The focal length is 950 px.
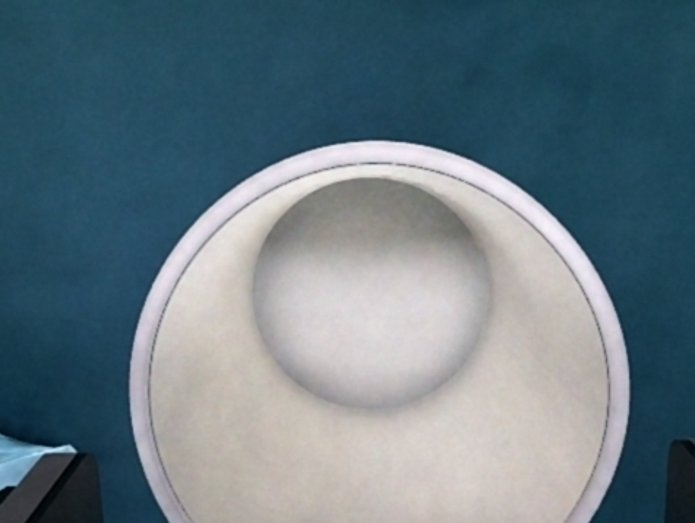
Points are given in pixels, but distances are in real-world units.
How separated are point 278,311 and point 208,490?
0.215 feet

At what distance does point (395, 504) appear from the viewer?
17.7 centimetres

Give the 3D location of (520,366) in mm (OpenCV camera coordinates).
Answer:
(33, 20, 184)

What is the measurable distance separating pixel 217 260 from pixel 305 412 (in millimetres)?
58

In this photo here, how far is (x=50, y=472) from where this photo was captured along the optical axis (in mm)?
131

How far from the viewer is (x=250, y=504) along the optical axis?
162mm

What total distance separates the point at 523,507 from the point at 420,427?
5.0 centimetres

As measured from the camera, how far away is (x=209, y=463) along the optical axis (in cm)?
15.9

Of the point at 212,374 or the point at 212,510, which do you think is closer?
the point at 212,510

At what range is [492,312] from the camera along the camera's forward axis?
0.684ft

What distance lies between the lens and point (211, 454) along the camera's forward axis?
16.2 cm

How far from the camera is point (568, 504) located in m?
0.14

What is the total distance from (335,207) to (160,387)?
7.6cm

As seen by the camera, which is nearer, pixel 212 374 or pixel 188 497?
pixel 188 497

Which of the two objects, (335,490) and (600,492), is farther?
(335,490)

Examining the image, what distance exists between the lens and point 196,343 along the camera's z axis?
16.6 cm

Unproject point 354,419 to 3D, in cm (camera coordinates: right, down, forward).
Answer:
(0.2, 3.5, 21.2)

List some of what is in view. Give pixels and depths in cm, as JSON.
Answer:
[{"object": "white paper cup", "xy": [331, 393], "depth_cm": 21.7}]
